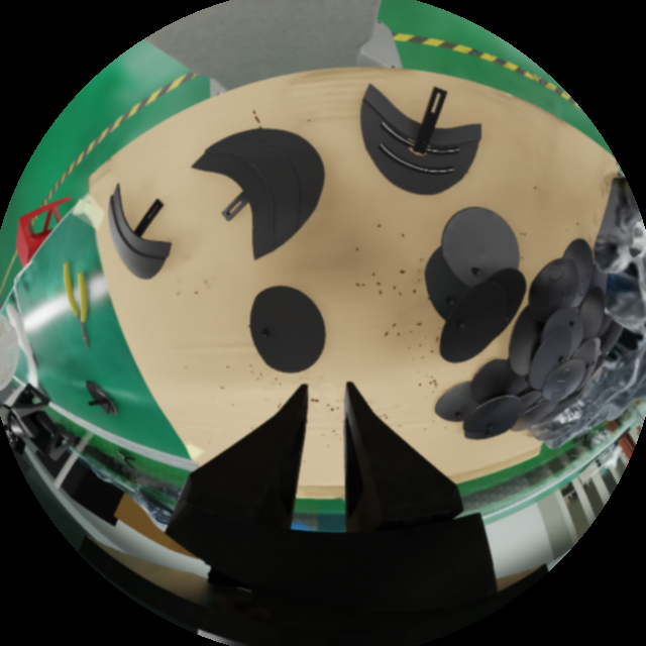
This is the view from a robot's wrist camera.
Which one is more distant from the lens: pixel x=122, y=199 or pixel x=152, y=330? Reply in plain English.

For pixel x=122, y=199 versus pixel x=152, y=330, the deeper object is pixel x=152, y=330.

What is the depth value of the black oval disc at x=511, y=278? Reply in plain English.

Measured from the camera, the black oval disc at x=511, y=278 is 12.5 centimeters away.

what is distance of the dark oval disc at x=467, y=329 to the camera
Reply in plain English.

The distance between the lens and the dark oval disc at x=467, y=329 is 14.9 centimeters.

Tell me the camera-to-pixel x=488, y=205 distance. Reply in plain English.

The distance between the lens and pixel x=488, y=205 is 11.2 centimeters.

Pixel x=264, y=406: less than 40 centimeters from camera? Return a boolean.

true

